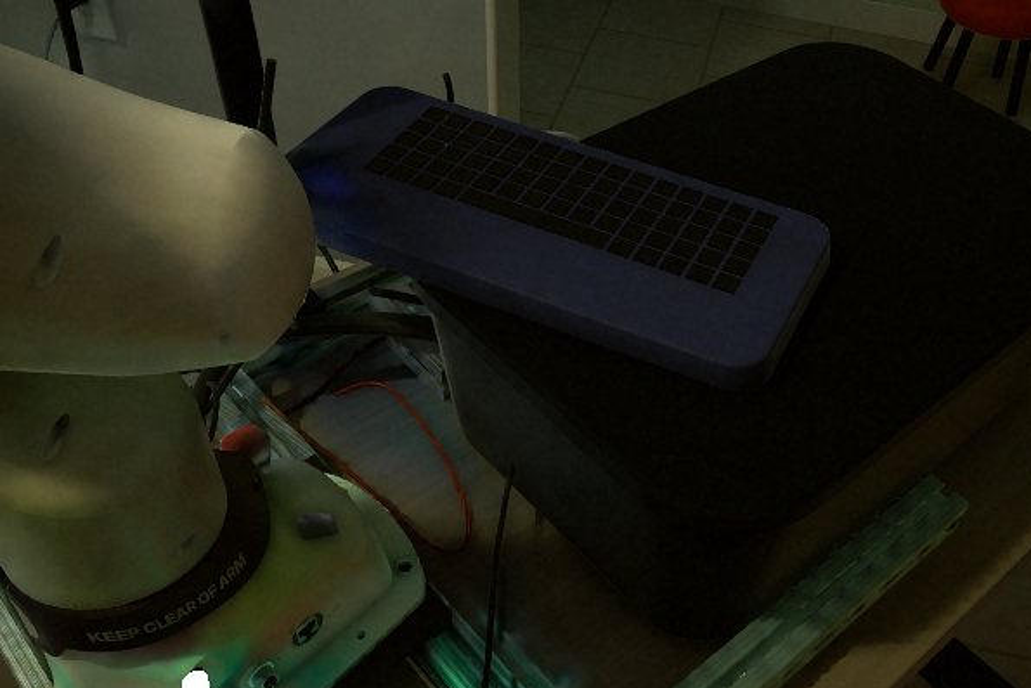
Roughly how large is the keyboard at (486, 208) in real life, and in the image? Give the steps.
Real size ≈ 38.2 cm
Edges: (296, 145), (801, 314)
Size in the image = √((801 - 296)² + (314 - 145)²) = 533 px
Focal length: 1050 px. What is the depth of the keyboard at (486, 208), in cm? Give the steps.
Distance from the camera = focal length · real size / size in the image = 1050 · 38.2 / 533 = 75.3 cm
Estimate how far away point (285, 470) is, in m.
0.66
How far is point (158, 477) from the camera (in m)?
0.49
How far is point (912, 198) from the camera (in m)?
0.82
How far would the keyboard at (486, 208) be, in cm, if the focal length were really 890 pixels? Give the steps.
Distance from the camera = focal length · real size / size in the image = 890 · 38.2 / 533 = 63.8 cm
